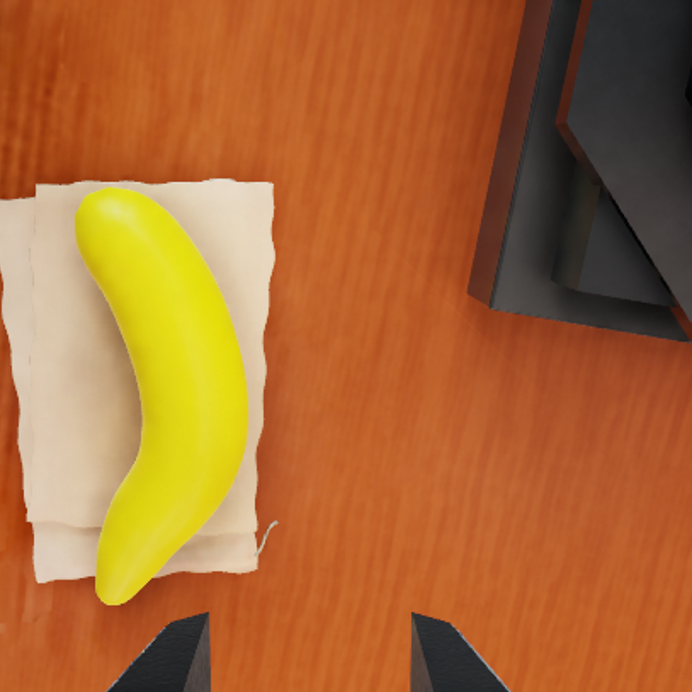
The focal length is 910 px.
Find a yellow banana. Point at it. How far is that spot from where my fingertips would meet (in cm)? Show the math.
Where the fingertips would meet: at (310, 670), depth ≈ 17.9 cm
Yellow banana: at (165, 475), depth ≈ 24.5 cm
Ahead = object depth - fingertip depth = 24.5 - 17.9 = 6.6 cm
Right of the fingertips ≈ -4.0 cm
Down from the fingertips ≈ -3.1 cm
Distance = √(ahead² + right² + down²) = √(6.6² + (-4.0)² + (-3.1)²) = 8.3 cm
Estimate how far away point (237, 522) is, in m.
0.28
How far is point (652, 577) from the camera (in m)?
0.29
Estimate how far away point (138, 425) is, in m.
0.27
